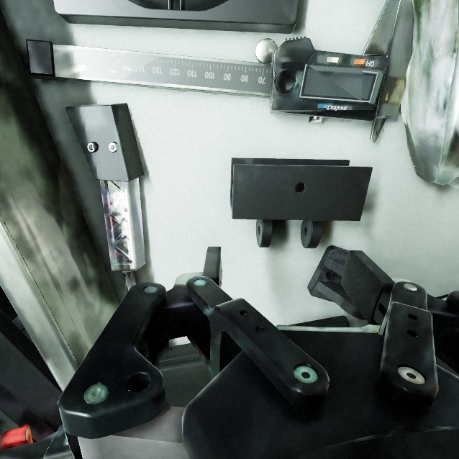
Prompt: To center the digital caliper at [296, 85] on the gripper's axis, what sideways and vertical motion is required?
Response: 8 mm to the right, then 86 mm up

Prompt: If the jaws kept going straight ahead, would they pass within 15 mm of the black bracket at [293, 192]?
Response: No

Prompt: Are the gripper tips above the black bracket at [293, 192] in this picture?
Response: No

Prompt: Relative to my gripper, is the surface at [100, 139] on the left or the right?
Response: Left

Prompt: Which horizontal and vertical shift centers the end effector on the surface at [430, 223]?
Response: 114 mm to the right, then 3 mm up

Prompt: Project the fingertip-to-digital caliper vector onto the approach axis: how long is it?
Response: Roughly 40 mm

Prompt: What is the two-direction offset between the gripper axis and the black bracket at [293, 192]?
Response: 8 mm to the right, then 32 mm up

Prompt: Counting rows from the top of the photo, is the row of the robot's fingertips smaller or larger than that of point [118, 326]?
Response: Smaller

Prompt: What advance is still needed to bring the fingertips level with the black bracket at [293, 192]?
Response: Roughly 18 mm

